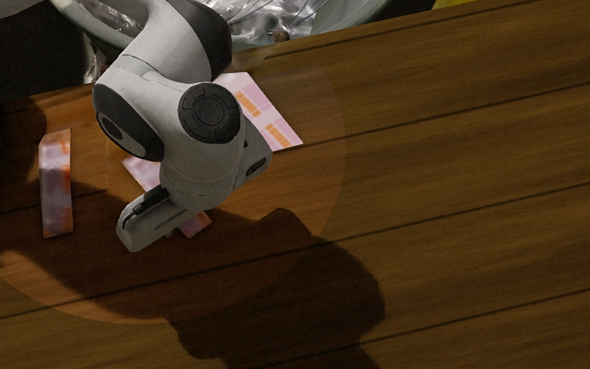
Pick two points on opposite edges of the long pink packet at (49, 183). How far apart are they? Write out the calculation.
Real size ≈ 3.7 cm
Edges: (39, 184), (69, 182)
Apparent size = √((69 − 39)² + (184 − 182)²) = 30 px
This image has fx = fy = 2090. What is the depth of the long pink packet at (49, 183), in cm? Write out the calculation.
Depth = focal length × real size / apparent size = 2090 × 3.7 / 30 = 257.8 cm
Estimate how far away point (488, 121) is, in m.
2.62
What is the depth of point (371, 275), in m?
2.50
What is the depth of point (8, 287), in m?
2.48
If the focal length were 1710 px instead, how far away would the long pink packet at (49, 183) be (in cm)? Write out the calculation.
Depth = focal length × real size / apparent size = 1710 × 3.7 / 30 = 210.9 cm
